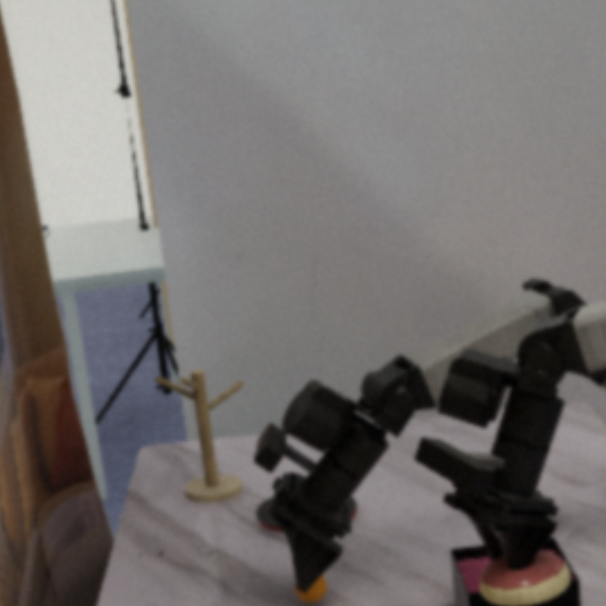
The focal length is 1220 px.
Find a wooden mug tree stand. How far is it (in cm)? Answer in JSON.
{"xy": [210, 492], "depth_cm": 188.2}
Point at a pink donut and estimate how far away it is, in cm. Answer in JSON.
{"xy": [528, 586], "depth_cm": 126.6}
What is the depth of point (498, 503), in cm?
122.6
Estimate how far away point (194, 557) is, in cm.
168.3
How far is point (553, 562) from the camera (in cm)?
130.2
